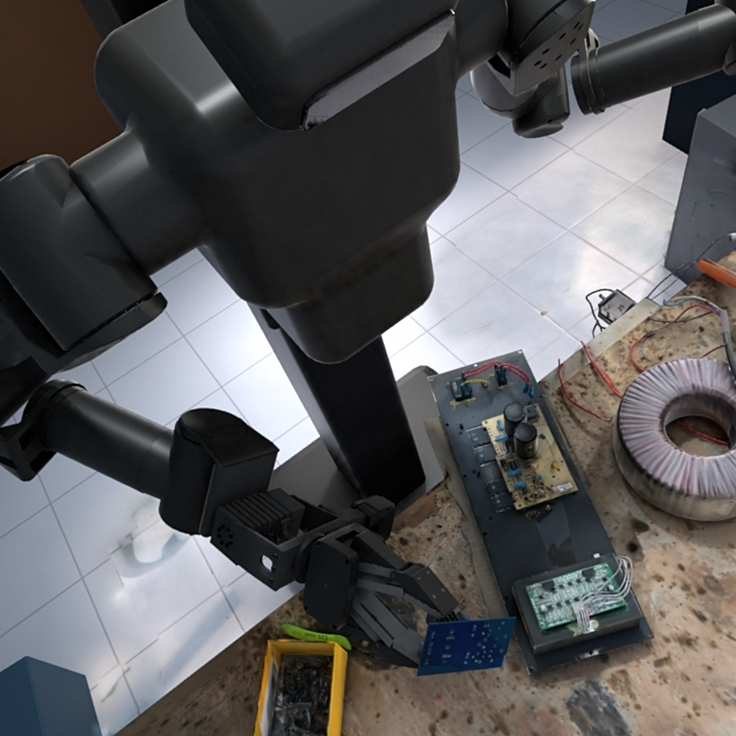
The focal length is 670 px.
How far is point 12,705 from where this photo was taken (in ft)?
4.69

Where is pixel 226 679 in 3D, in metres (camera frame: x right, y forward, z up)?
(-0.181, 0.850, -0.398)

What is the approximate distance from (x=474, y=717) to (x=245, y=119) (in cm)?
69.1

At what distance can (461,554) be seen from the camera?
89.0 centimetres

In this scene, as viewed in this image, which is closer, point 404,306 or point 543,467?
point 404,306

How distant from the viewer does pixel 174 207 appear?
49.6 centimetres

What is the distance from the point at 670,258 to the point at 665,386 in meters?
1.30

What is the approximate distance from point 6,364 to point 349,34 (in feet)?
1.58

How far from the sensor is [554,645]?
2.516 ft

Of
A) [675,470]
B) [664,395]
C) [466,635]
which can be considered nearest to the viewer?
[466,635]

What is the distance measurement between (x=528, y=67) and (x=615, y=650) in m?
0.65

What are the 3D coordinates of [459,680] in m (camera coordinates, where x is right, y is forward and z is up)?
(0.111, 0.802, -0.377)

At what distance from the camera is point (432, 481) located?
5.073ft

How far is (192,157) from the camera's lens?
474 millimetres

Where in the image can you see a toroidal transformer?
(677, 482)

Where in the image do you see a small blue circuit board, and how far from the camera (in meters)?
(456, 646), 0.548 meters

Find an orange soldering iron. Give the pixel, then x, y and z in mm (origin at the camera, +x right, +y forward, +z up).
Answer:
(719, 273), at (540, 1029, 145)

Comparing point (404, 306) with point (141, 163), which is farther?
point (404, 306)

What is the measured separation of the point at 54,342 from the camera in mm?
549

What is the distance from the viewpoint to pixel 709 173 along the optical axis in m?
1.70

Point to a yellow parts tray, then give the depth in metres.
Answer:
(276, 646), 0.838 metres
